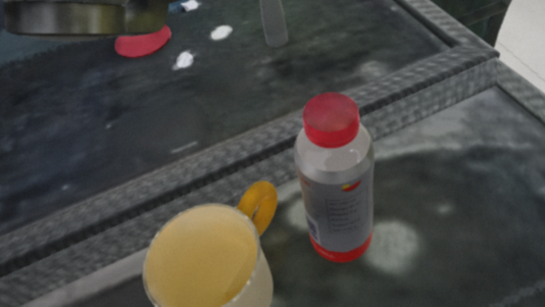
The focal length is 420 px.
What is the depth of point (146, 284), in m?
0.319
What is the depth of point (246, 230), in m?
0.364
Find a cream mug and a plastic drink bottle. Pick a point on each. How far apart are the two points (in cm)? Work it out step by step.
Cream mug: at (229, 271), depth ~ 40.1 cm
Plastic drink bottle: at (332, 188), depth ~ 30.1 cm
Gap in the image plane ~ 13.2 cm
Depth gap = 40.1 - 30.1 = 10.0 cm
Distance = sqrt(gap in the image plane**2 + depth gap**2) = sqrt(13.2**2 + 10.0**2) = 16.6 cm
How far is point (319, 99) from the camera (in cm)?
29.5
